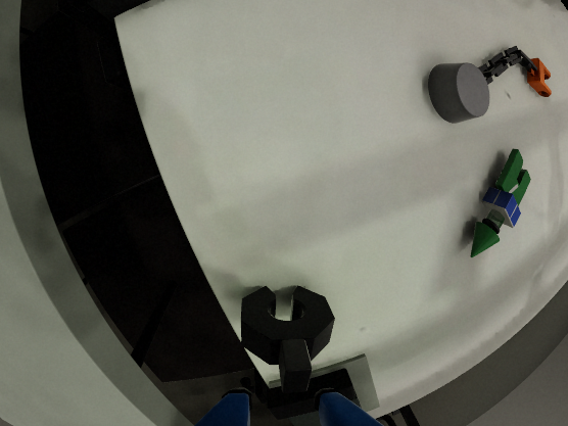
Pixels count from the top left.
range to the black octagonal ring at (314, 328) ... 10 centimetres
measured depth of pixel (479, 294) ... 16 centimetres
the green blue toy at (510, 199) ↔ the grey cylinder at (468, 89) distance ... 7 centimetres
the green blue toy at (510, 199) z distance from camera ... 11 centimetres
camera depth of the grey cylinder at (468, 89) ... 9 centimetres
pixel (107, 336)–the black octagonal ring at (314, 328) distance ... 19 centimetres
